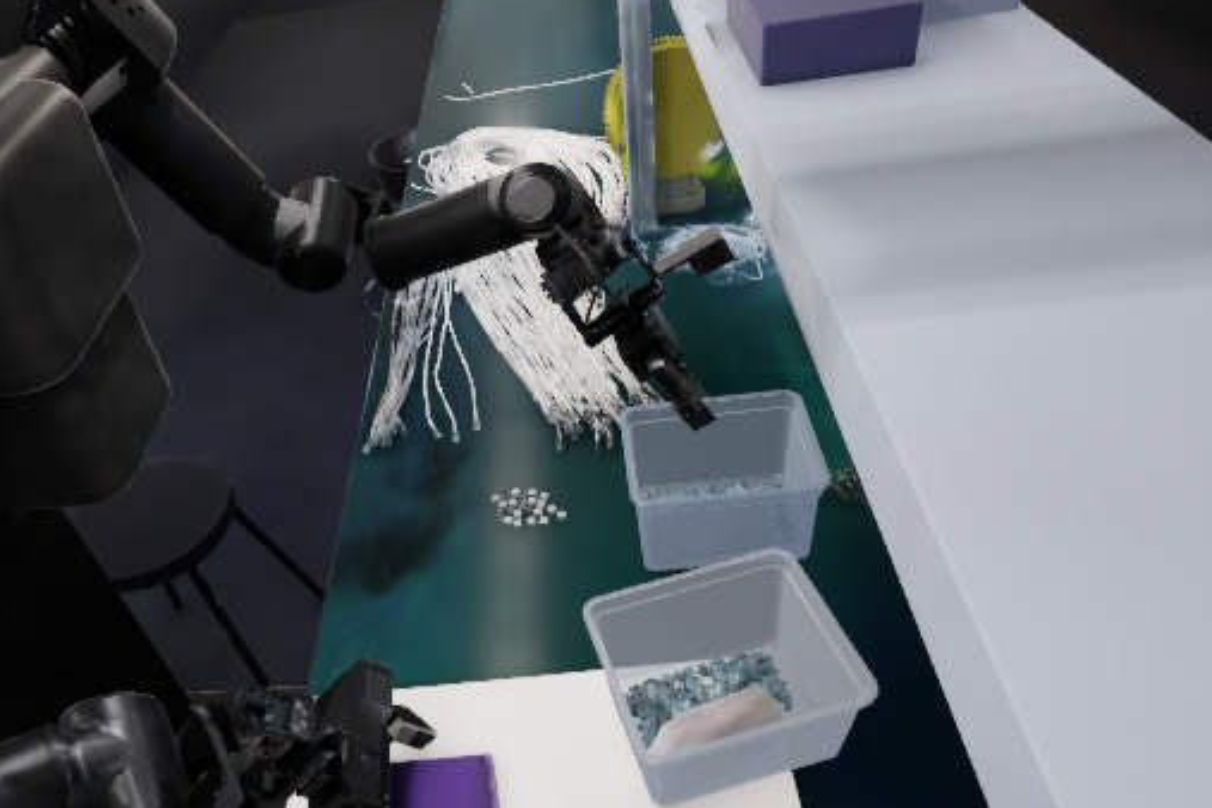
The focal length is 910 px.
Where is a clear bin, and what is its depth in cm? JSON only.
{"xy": [775, 433], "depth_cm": 106.1}
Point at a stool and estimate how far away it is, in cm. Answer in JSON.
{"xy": [132, 551], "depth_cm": 155.7}
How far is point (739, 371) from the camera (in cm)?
126.4
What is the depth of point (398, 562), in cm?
109.6
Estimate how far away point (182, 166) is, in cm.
89.1
